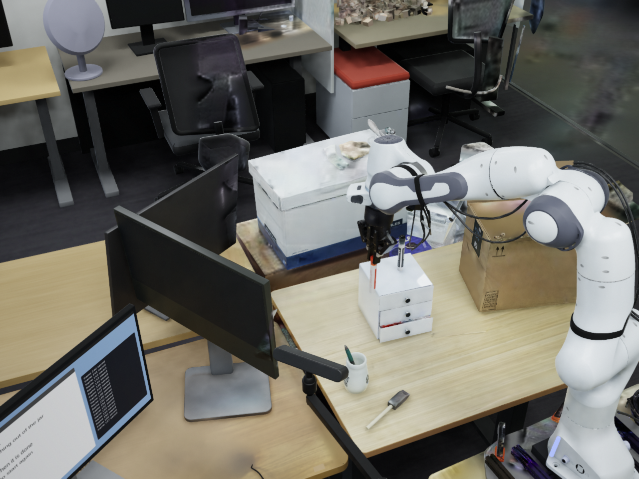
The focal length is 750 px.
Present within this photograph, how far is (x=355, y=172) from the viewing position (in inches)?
101.83

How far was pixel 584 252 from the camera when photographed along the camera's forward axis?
4.848 ft

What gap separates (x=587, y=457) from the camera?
167.5 centimetres

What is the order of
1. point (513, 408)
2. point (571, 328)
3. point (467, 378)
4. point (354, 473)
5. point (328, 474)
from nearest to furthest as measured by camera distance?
point (571, 328) < point (328, 474) < point (467, 378) < point (354, 473) < point (513, 408)

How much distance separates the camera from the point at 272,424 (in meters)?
2.026

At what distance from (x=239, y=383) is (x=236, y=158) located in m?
0.695

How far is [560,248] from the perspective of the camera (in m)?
1.486

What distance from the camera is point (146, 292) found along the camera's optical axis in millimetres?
2106

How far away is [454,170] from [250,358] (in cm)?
72.4

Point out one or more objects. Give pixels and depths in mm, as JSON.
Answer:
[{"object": "monitor", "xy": [180, 288], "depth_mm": 1963}]

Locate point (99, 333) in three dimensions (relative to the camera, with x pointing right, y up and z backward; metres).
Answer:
(-0.490, -0.209, -1.669)

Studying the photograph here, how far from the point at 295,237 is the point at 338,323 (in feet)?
1.506

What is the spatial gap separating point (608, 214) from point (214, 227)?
1189 millimetres

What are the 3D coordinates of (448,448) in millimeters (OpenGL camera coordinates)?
(490, -796, -2855)

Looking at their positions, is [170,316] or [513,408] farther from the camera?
[513,408]

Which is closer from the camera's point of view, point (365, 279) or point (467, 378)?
point (467, 378)

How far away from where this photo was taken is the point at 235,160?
2337mm

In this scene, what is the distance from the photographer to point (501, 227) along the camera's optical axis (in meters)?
2.335
